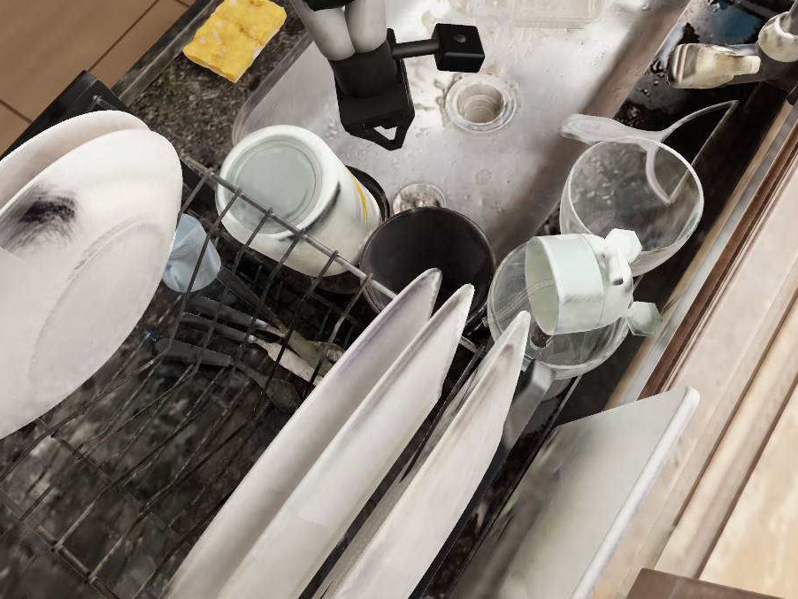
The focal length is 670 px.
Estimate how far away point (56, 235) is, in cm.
32.1
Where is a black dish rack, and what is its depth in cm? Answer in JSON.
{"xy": [202, 194], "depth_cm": 65.4}
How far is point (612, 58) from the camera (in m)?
0.87
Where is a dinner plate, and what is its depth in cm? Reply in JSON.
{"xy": [480, 408], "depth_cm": 22.2}
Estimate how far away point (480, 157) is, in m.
0.84
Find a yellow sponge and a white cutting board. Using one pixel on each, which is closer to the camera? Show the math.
Yellow sponge: at (230, 21), depth ~ 75.6 cm
White cutting board: at (602, 487), depth ~ 31.5 cm
Comparison: 31.5 < 75.6
Answer: white cutting board
